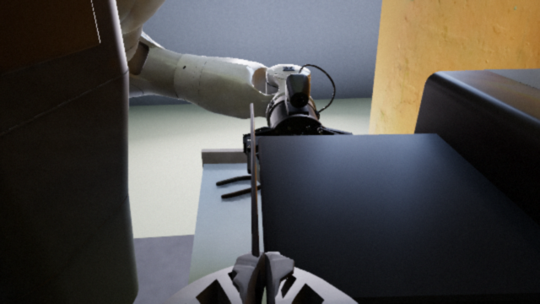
(1) Which one is less deep in the scene, the dark pliers located at (239, 177) or the point at (69, 155)? Tell me briefly.
Solution: Should be the point at (69, 155).
(2) Which one is less deep in the scene, the point at (125, 289) or the point at (267, 279)? Tell me briefly.
Solution: Should be the point at (267, 279).
(3) Which one is less deep in the scene, the point at (99, 234) or the point at (286, 295)? Tell me briefly.
Solution: Should be the point at (286, 295).
(4) Which one is less deep in the scene, the point at (291, 279) or the point at (57, 256)? Tell me briefly.
Solution: Should be the point at (291, 279).
